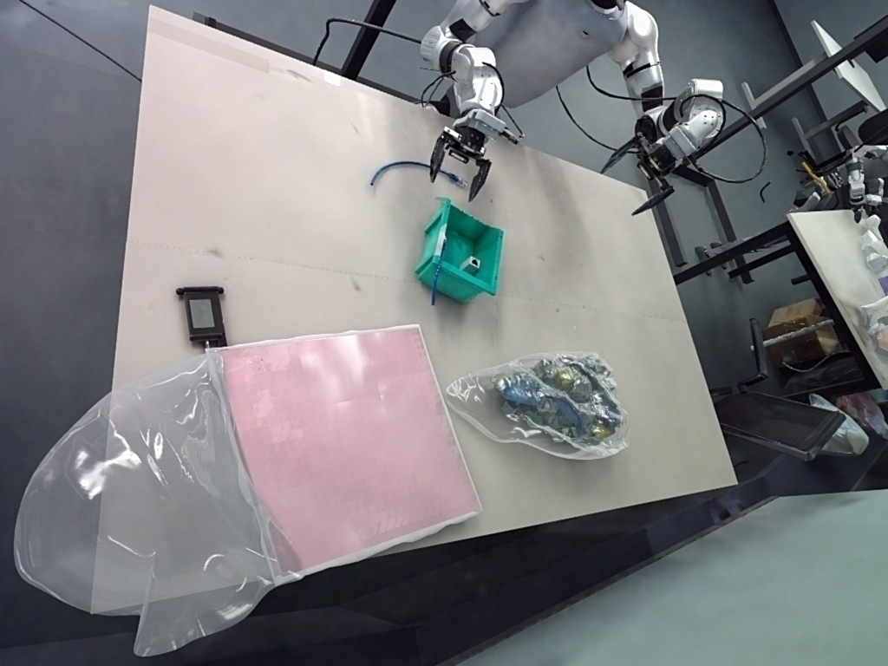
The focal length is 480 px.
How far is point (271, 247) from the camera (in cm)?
68.0
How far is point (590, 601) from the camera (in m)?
1.058
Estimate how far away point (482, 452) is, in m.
0.752
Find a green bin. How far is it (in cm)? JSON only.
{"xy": [474, 242], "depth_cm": 90.1}
